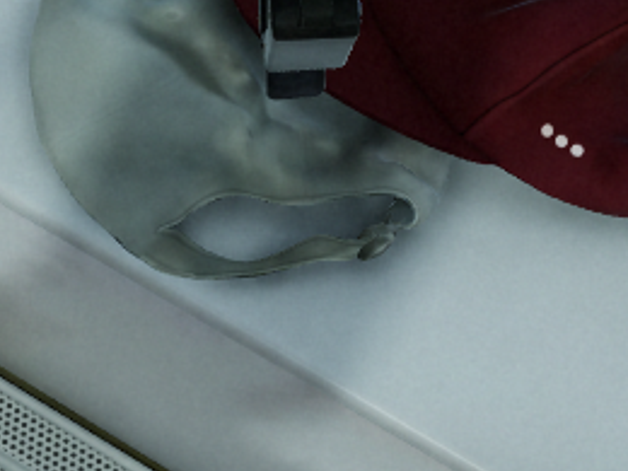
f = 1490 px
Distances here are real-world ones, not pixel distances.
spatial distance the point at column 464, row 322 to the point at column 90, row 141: 7.1 inches
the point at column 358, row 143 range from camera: 26.1 inches
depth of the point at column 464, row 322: 25.5 inches
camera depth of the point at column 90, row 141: 25.0 inches
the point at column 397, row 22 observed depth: 26.7 inches
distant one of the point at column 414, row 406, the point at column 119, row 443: the point at column 119, row 443
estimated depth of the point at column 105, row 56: 25.2 inches
